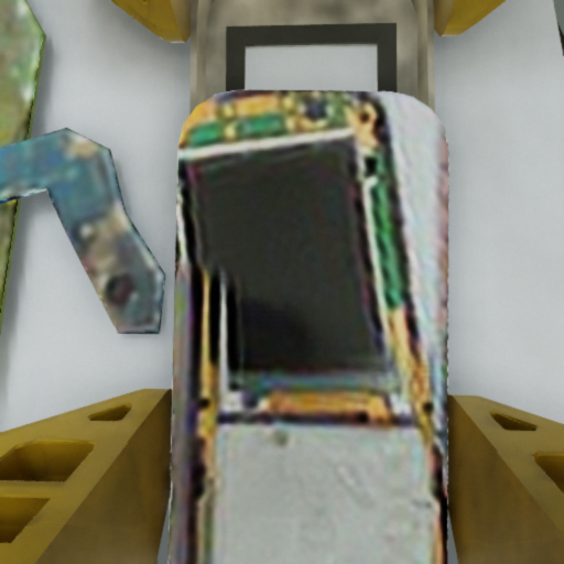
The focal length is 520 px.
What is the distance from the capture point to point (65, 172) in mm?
106

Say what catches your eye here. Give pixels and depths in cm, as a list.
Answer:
- opened phone component (292, 449): 9.1 cm
- small blue circuit board (85, 215): 10.6 cm

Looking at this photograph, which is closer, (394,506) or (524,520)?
(524,520)

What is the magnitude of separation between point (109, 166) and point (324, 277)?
0.05 m

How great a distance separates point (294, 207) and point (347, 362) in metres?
0.03

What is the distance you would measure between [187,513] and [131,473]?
0.02m

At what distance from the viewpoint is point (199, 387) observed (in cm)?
9.2

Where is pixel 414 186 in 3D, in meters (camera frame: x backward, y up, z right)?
(-0.093, 0.017, 0.024)

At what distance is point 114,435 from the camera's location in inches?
2.90

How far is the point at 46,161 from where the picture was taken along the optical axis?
0.345 ft

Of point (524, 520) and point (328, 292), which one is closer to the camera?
point (524, 520)

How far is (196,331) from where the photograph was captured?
0.305 ft

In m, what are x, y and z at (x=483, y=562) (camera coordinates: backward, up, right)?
(-0.075, -0.041, 0.029)

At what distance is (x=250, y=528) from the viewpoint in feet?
0.30

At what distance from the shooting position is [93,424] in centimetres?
7.7

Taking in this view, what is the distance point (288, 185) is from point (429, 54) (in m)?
0.04

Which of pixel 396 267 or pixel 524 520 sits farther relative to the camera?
pixel 396 267

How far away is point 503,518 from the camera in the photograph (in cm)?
6.8
